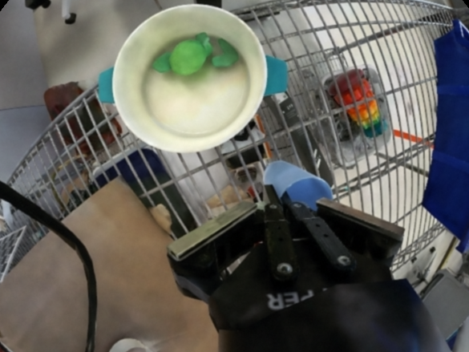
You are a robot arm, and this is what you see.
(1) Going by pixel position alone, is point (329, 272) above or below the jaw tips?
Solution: below
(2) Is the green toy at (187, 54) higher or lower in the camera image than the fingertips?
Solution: higher
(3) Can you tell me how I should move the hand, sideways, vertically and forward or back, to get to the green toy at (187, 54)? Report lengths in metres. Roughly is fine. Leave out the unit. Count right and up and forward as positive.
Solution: (-0.07, 0.12, 0.02)
